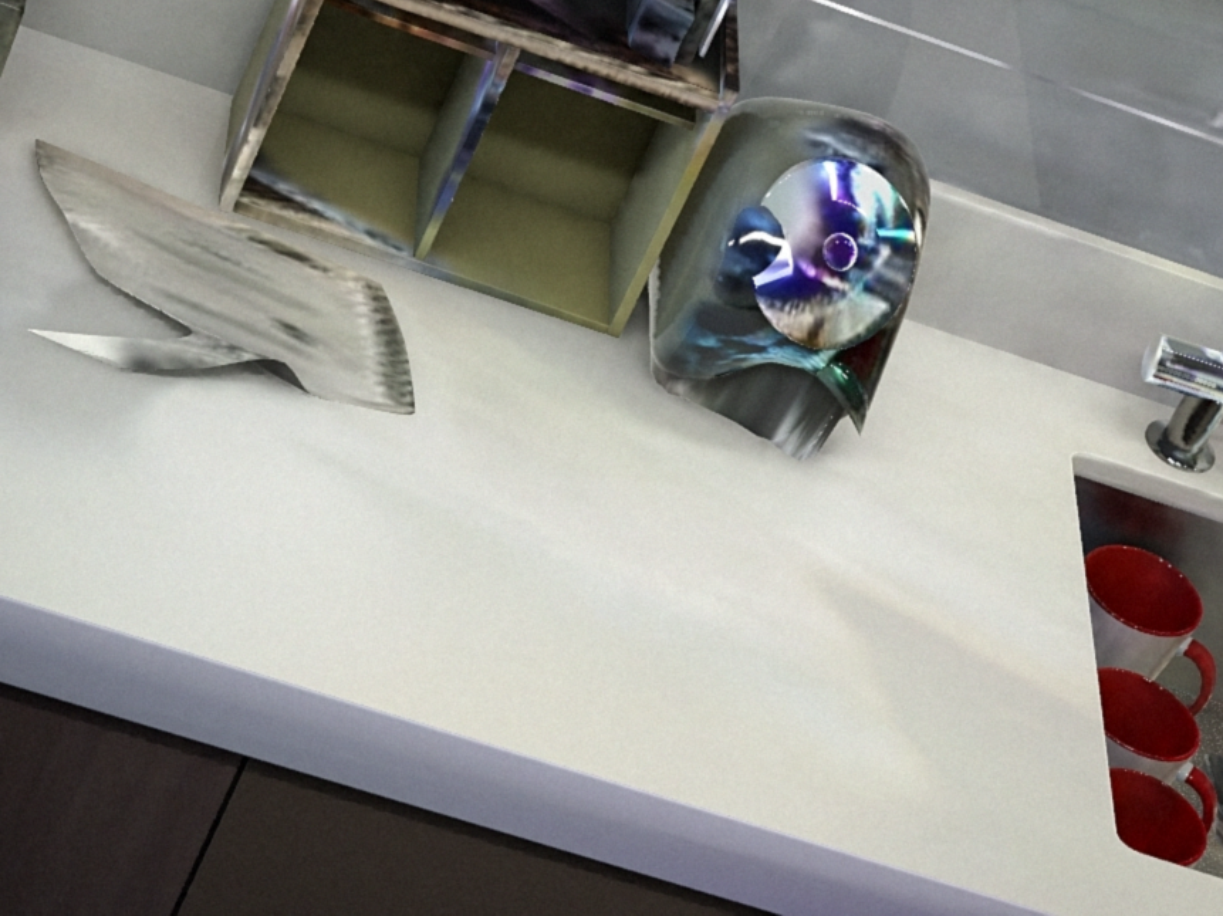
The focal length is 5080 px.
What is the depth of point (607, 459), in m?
3.207
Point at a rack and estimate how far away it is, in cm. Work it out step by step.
Location: (470, 114)
Opposite edges: (262, 27), (698, 172)
Apparent span = √((698 − 262)² + (172 − 27)²) = 459 px
Actual span ≈ 29.5 cm
Depth = focal length × actual span / apparent span = 5080 × 29.5 / 459 = 326.5 cm
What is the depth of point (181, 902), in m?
3.016
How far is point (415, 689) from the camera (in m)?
2.946
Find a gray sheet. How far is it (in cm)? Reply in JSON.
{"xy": [364, 348], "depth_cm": 319.1}
